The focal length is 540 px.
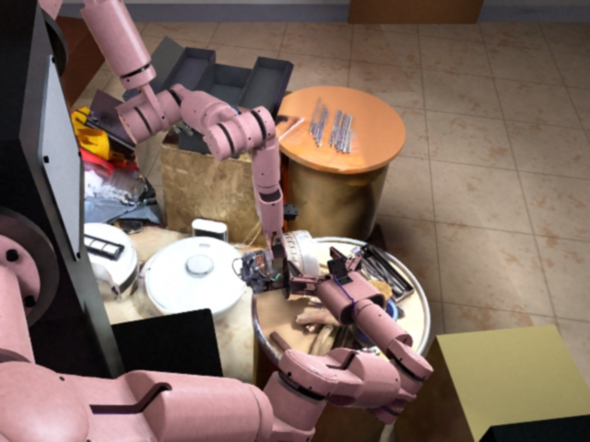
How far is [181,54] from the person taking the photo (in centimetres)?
195.4

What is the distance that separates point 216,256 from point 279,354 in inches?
33.86

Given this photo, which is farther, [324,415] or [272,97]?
[272,97]

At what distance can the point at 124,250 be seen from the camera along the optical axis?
189.9cm

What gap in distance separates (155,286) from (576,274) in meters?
1.57

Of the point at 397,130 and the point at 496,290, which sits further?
the point at 496,290

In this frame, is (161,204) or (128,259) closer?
(128,259)

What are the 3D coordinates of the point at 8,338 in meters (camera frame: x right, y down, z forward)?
(-0.214, 0.088, 0.406)

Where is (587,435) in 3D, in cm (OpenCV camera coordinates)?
(53.4, 39.1, 99.2)

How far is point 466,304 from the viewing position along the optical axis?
195.0 cm

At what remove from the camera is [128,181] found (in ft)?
6.77

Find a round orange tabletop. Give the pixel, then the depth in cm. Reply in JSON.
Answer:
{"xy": [368, 130], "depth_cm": 176.8}

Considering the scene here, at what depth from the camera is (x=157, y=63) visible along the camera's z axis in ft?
6.12

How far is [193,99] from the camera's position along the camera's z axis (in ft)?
3.12

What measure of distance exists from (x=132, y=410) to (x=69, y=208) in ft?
1.12

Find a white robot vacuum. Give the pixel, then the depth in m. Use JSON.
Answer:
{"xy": [119, 277], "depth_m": 1.815}

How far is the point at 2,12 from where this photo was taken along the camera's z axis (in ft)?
2.12

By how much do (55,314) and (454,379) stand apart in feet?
2.79

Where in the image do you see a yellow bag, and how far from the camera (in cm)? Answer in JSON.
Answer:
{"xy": [93, 143], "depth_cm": 202.3}

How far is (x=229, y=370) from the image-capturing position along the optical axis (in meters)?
1.71
